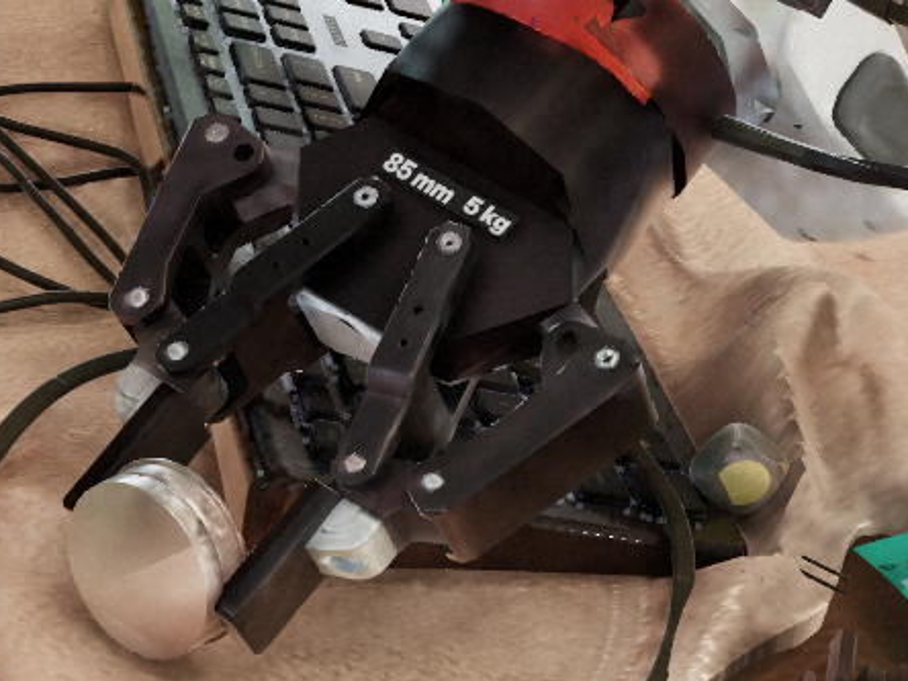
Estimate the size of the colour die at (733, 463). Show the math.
Actual span ≈ 2.4 cm
Opposite edges: (709, 439), (768, 498)
Span in the image = sqrt((768 - 709)^2 + (498 - 439)^2) = 83 px
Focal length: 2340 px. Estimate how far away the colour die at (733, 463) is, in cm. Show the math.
Distance = focal length * actual span / span in the image = 2340 * 2.4 / 83 = 67.7 cm
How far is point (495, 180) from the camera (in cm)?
54.8
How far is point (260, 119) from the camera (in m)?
0.768
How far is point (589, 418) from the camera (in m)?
0.515
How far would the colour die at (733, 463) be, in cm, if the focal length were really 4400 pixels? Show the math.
Distance = focal length * actual span / span in the image = 4400 * 2.4 / 83 = 127.2 cm
